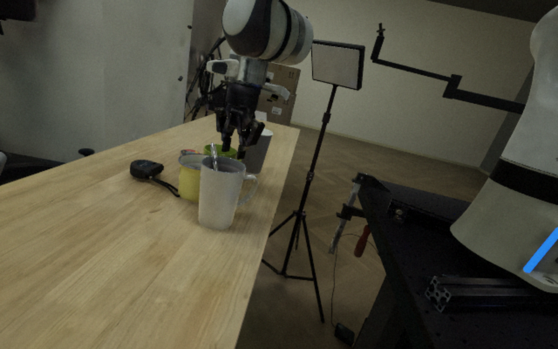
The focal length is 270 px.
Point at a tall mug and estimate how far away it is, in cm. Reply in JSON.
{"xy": [228, 181], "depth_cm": 47.4}
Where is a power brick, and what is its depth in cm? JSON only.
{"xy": [343, 331], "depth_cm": 113.5}
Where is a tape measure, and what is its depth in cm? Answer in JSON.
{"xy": [139, 169], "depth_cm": 61.8}
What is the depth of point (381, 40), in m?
0.641
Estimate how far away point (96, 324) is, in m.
0.305
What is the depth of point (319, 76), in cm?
107.2
